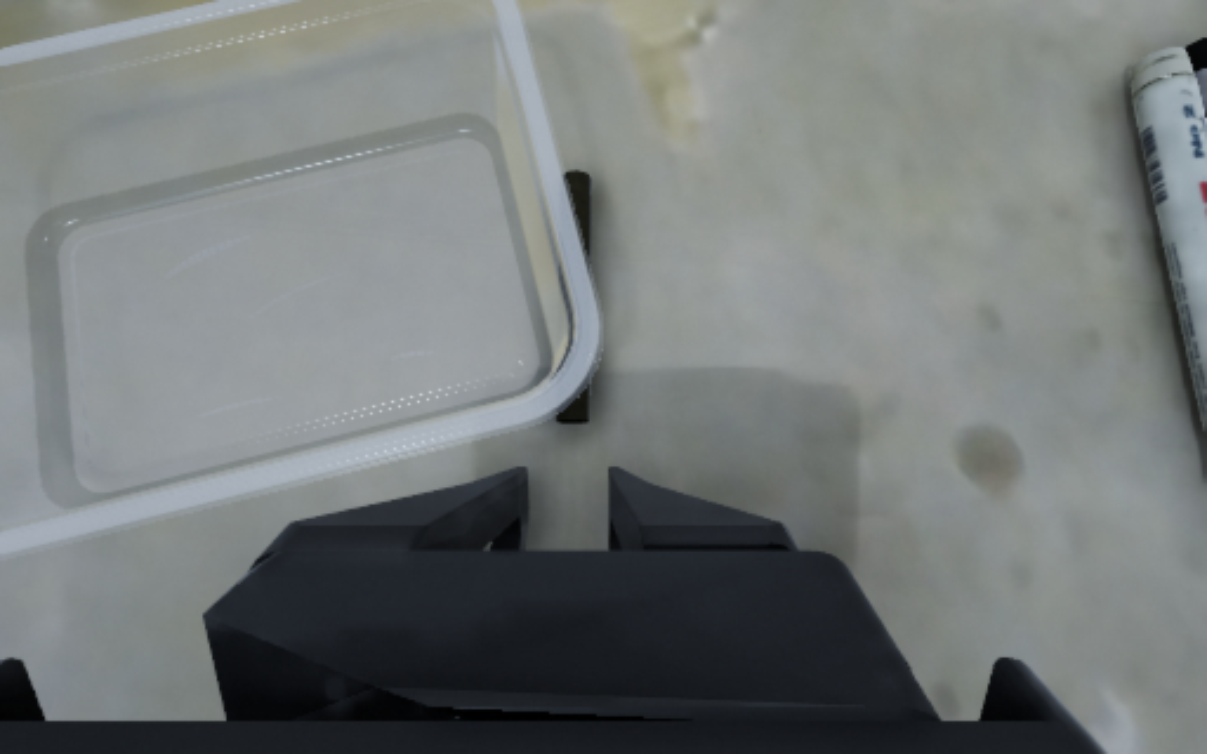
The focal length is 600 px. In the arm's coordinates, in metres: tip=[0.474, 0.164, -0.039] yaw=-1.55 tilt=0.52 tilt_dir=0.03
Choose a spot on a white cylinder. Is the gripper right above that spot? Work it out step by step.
White cylinder: pixel (1156, 64)
Going straight down, the gripper lands at: (573, 491)
Offset right in the picture: about 0.175 m
Offset up in the picture: about 0.125 m
Picture right, in the arm's axes = (cos(yaw), sin(yaw)) = (cos(-1.55), sin(-1.55)) = (0.021, -1.000)
Picture up, in the arm's axes = (-sin(yaw), cos(yaw)) = (1.000, 0.021)
Move = offset right * picture right + offset up * picture up = 0.175 * (0.021, -1.000) + 0.125 * (1.000, 0.021) = (0.129, -0.172) m
Goal = tip + move = (0.474, 0.164) + (0.129, -0.172) = (0.603, -0.008) m
Distance to move = sqrt(0.129^2 + (-0.172)^2) = 0.215 m
Lined up (within 0.02 m)? 0.215 >= 0.02, so no
